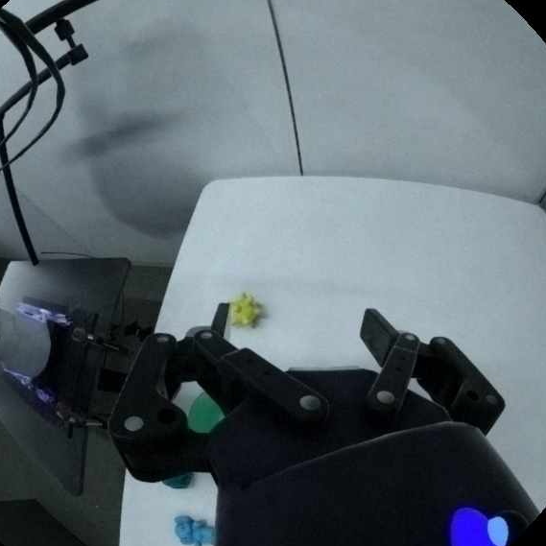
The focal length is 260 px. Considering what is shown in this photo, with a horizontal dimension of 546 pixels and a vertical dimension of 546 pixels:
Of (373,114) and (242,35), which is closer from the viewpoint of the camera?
(242,35)

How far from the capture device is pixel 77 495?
27.8 cm

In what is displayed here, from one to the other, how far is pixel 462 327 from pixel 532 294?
0.927 ft

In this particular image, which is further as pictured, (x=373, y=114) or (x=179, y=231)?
(x=179, y=231)

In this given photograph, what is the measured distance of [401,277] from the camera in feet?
1.717

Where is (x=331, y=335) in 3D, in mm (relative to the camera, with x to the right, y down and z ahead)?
(119, 125, 495)

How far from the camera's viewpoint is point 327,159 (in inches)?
25.58

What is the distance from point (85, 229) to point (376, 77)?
5.010 feet

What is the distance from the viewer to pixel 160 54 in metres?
0.390

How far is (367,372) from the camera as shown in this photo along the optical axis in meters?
0.090

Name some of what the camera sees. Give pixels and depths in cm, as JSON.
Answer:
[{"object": "yellow spiky toy", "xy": [246, 310], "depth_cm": 49.2}, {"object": "light blue toy elephant", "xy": [201, 534], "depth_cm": 30.2}]

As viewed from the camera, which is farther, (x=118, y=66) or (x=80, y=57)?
(x=118, y=66)

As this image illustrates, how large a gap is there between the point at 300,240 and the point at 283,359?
283 mm

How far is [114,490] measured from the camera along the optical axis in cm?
83.3

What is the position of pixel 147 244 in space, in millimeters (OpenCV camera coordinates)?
(-672, -157, 1248)

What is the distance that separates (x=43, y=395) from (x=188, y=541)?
1.516 ft

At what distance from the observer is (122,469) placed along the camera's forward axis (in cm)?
89.9

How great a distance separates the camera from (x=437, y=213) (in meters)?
0.584
